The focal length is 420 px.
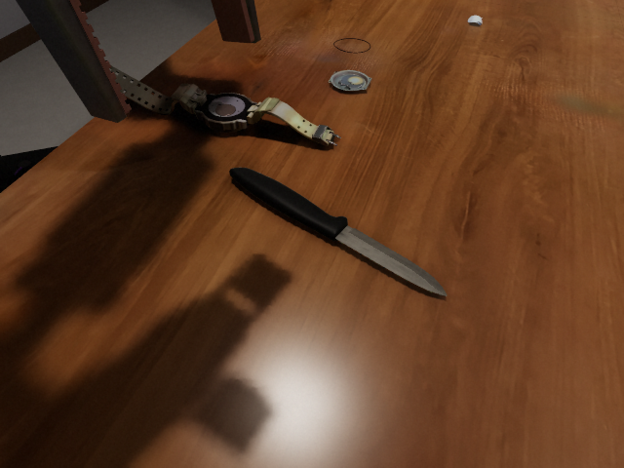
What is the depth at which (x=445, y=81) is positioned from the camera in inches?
18.69

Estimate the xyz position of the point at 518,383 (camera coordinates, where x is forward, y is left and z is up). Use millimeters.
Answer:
(250, -123, -89)

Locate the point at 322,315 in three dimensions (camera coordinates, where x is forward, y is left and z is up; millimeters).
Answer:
(278, -7, -54)

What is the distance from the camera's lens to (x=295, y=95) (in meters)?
0.45

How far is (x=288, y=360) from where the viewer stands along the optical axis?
258 millimetres

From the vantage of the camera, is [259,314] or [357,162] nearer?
[259,314]

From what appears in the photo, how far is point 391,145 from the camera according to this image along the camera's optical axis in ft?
1.30

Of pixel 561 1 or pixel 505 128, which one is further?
pixel 561 1

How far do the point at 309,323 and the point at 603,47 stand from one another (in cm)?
54.3

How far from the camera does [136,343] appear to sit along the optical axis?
264 millimetres

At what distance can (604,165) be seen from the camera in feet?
1.25

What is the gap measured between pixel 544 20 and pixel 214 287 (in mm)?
592

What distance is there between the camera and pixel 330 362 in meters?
0.26

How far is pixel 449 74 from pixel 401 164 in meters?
0.18

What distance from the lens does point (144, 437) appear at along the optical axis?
0.23 m

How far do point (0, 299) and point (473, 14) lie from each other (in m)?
0.65

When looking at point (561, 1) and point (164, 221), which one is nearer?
point (164, 221)

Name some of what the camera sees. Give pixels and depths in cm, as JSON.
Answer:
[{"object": "white strap watch", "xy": [221, 118], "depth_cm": 39.6}, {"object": "black handled knife", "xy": [294, 203], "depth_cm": 33.0}]
